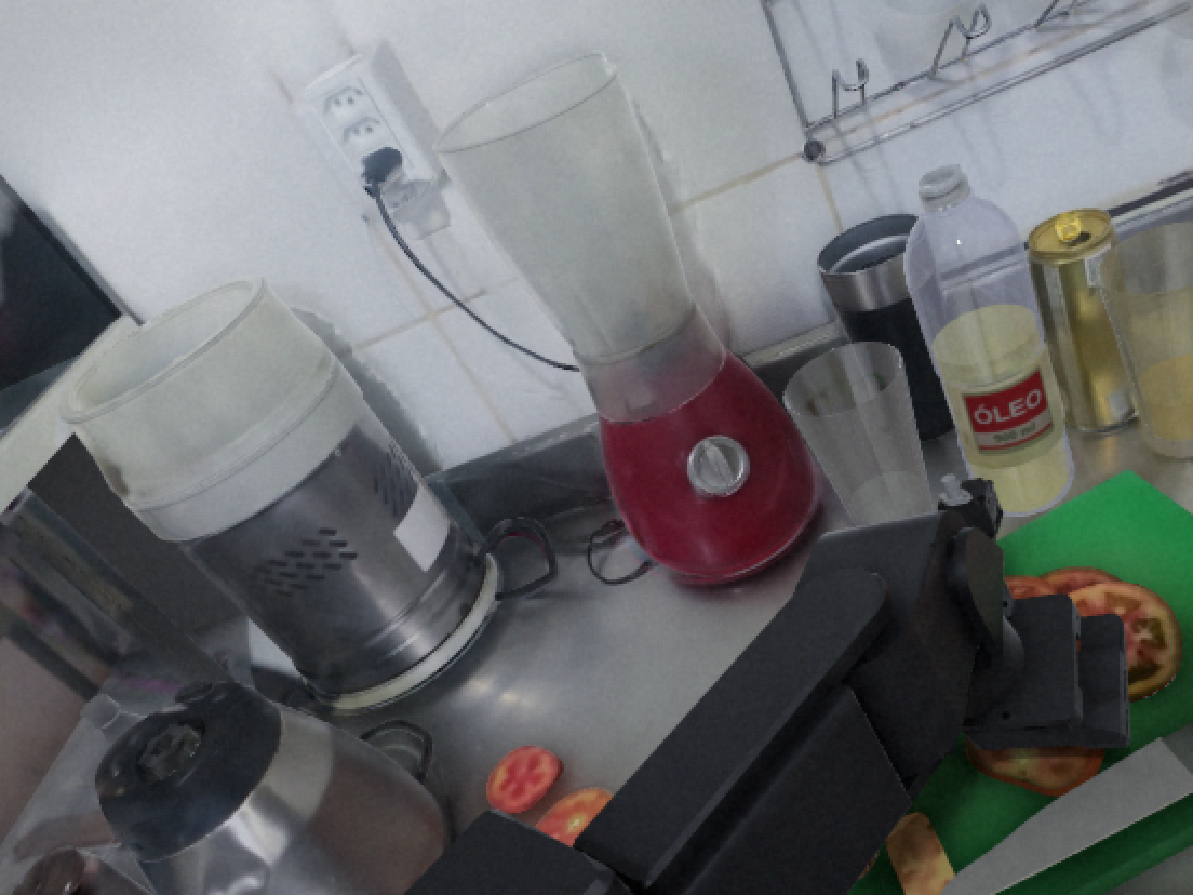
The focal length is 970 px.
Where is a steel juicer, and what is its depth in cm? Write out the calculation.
Location: (370, 610)
Endpoints: (269, 637), (438, 499)
Apparent size = √((438 − 269)² + (637 − 499)²) = 218 px
Actual size ≈ 18.6 cm
Distance from the camera = focal length × actual size / apparent size = 970 × 18.6 / 218 = 82.8 cm
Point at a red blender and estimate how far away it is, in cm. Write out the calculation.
Location: (692, 515)
Endpoints: (676, 408), (755, 563)
Apparent size = √((755 − 676)² + (563 − 408)²) = 174 px
Actual size ≈ 13.8 cm
Distance from the camera = focal length × actual size / apparent size = 970 × 13.8 / 174 = 76.9 cm
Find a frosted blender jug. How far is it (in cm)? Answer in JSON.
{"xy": [584, 197], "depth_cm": 62.3}
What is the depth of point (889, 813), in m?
0.352
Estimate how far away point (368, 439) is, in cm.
79.8
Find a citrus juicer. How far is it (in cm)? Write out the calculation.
Location: (234, 429)
Endpoints: (109, 486), (313, 332)
Apparent size = √((313 − 109)² + (486 − 332)²) = 256 px
Actual size ≈ 18.9 cm
Distance from the camera = focal length × actual size / apparent size = 970 × 18.9 / 256 = 71.6 cm
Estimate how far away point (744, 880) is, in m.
0.309
